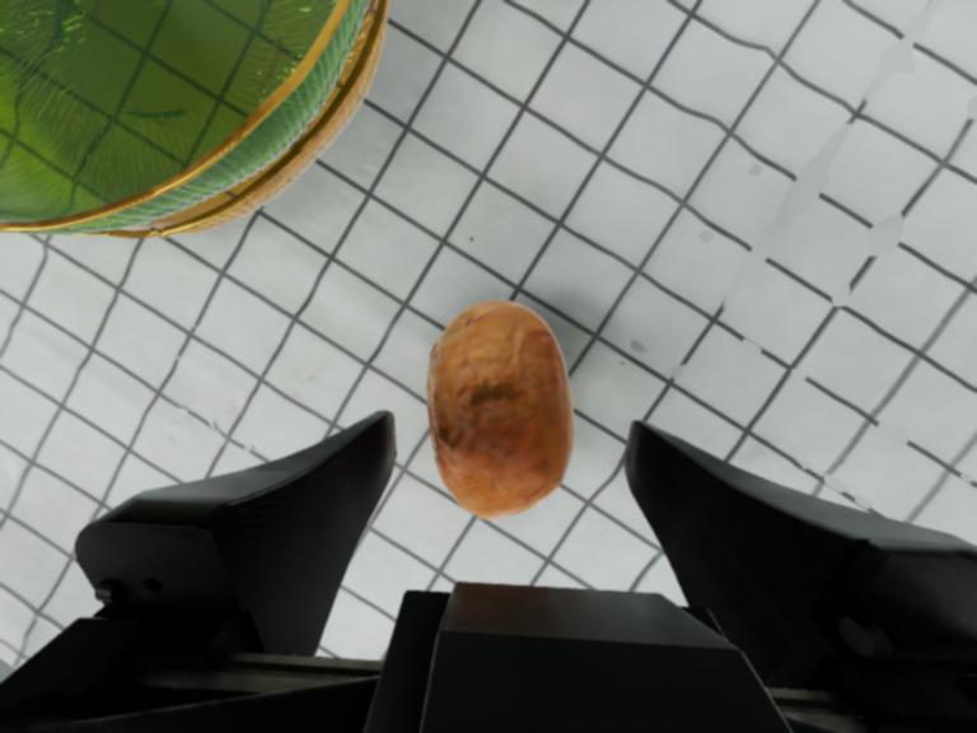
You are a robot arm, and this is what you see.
Q1. is the orange brown potato thinner than 140 mm across
A1. Yes.

Q2. Depth estimate for the orange brown potato, please. (Unit: mm)
A2. Approx. 93 mm.

